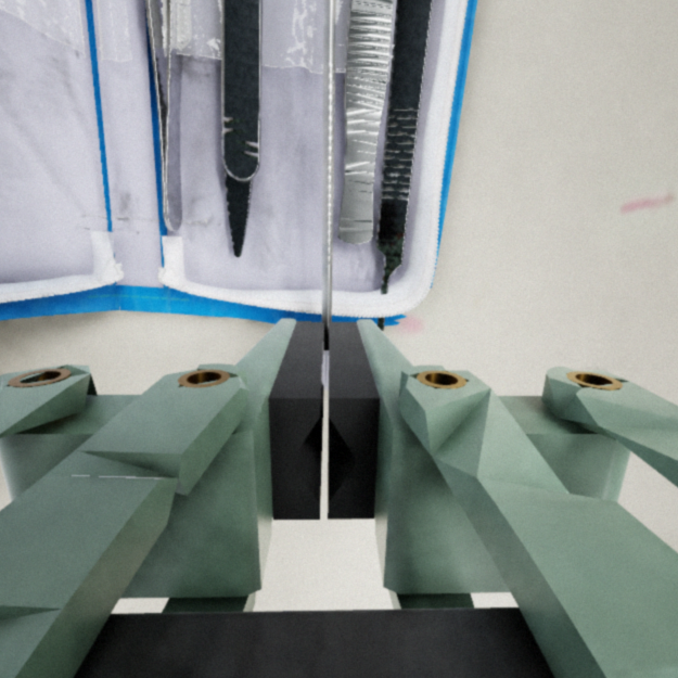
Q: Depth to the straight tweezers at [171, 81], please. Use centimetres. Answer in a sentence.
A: From the lens, the straight tweezers at [171, 81] is about 9.3 cm away.
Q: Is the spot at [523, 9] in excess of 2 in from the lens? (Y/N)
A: Y
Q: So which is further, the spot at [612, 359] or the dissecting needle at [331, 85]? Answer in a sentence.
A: Of the spot at [612, 359] and the dissecting needle at [331, 85], the one sitting further away is the spot at [612, 359].
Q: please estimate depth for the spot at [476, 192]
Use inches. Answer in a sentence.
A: Looking through the camera, the spot at [476, 192] is about 4.4 in away.
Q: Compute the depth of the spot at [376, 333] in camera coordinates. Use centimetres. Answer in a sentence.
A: The distance between the lens and the spot at [376, 333] is 8.7 cm.
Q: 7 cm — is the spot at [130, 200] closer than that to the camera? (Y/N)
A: N
